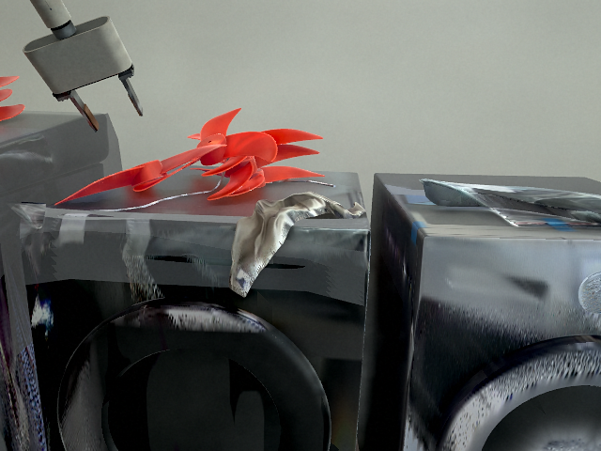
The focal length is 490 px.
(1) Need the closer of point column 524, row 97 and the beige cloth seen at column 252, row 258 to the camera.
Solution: the beige cloth seen at column 252, row 258
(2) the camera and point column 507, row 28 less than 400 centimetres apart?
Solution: yep
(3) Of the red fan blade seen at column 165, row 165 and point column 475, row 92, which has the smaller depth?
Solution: the red fan blade seen at column 165, row 165
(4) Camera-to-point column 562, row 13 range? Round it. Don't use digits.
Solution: one hundred ninety-three centimetres
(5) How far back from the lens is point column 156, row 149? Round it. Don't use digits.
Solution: two hundred twenty-two centimetres
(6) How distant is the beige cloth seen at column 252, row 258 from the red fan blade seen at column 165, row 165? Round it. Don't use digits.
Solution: thirty-five centimetres
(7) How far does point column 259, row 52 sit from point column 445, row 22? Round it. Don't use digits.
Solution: seventy-seven centimetres
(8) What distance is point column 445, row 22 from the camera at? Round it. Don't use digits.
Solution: one hundred ninety-eight centimetres
